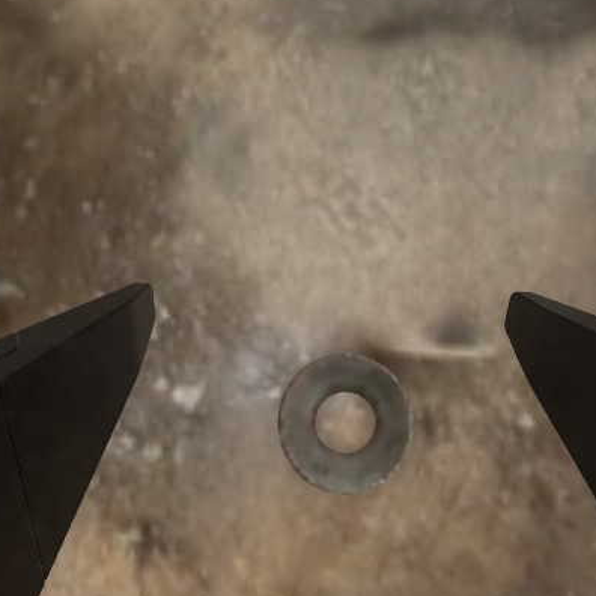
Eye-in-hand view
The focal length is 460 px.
the small grey disc aperture needed (mm): 56
